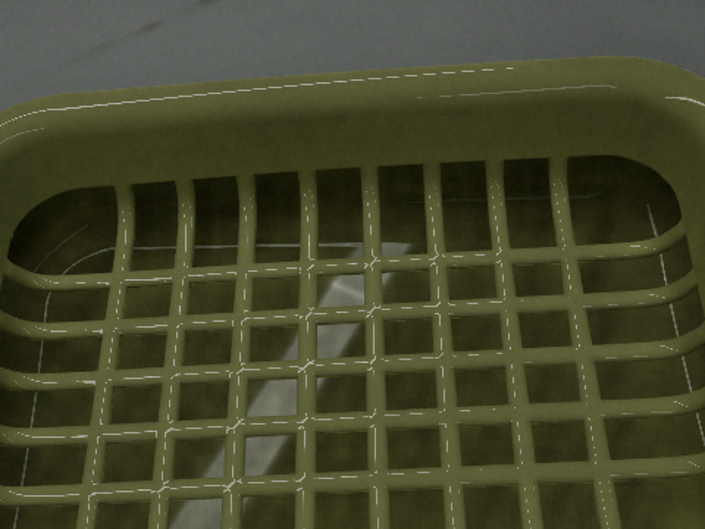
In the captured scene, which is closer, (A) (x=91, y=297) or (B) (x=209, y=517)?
(B) (x=209, y=517)

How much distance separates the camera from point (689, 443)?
156mm

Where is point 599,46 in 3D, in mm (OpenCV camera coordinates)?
(48, -42, 206)

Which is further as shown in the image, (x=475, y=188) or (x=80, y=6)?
(x=80, y=6)

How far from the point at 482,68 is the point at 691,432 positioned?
0.204 ft

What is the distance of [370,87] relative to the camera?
0.16 m

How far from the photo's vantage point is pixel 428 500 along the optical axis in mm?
155

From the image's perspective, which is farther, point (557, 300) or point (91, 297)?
point (91, 297)

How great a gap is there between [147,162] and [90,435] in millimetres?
44

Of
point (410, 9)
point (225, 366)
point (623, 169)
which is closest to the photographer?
point (225, 366)

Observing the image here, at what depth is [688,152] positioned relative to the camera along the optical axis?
6.09 inches

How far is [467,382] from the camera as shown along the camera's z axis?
0.541 ft

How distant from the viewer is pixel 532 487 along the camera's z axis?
5.48 inches

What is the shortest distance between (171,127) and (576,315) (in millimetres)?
67

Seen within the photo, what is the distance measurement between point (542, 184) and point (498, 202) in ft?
0.06

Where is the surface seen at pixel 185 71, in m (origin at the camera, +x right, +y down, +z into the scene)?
(-0.033, -0.038, 0.212)

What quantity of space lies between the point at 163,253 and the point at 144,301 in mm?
10

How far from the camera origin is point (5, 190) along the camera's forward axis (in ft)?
0.53

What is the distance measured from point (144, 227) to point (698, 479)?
0.326 feet

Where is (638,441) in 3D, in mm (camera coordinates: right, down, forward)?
(42, 26, 157)

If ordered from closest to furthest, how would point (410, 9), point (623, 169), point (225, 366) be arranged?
point (225, 366), point (623, 169), point (410, 9)

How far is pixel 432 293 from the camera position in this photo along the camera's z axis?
158 mm

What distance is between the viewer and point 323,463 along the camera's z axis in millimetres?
159
